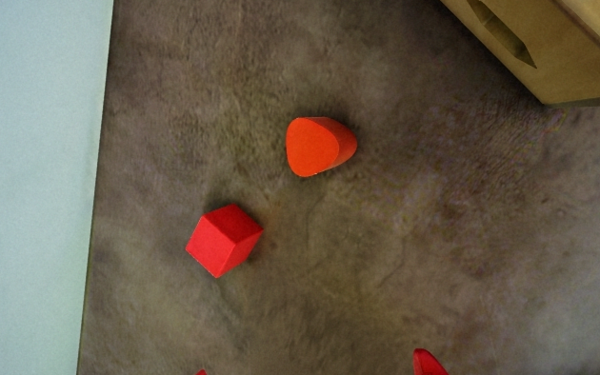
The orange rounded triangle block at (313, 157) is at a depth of 8.7 in.
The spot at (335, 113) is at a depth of 9.6 in.
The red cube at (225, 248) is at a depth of 10.4 in.
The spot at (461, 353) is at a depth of 9.3 in.
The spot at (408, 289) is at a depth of 9.6 in.
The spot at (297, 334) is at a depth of 11.8 in.
